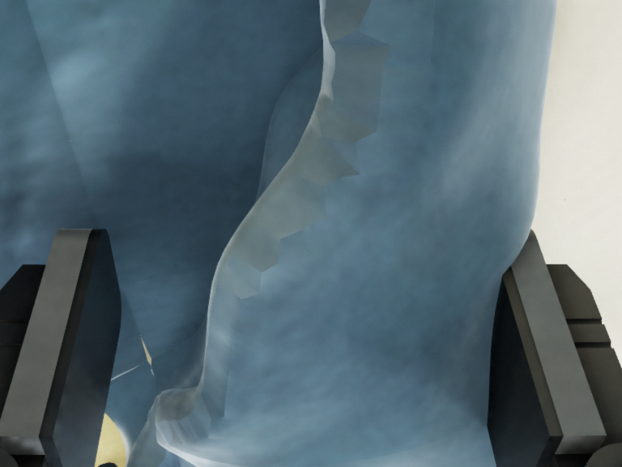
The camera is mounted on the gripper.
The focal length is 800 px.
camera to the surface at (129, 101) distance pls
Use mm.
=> 126 millimeters
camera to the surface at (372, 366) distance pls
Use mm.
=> 103 millimeters
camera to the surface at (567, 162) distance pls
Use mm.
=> 150 millimeters
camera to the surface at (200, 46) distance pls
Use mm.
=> 124 millimeters
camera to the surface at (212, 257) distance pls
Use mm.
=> 148 millimeters
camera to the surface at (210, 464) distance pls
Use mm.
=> 119 millimeters
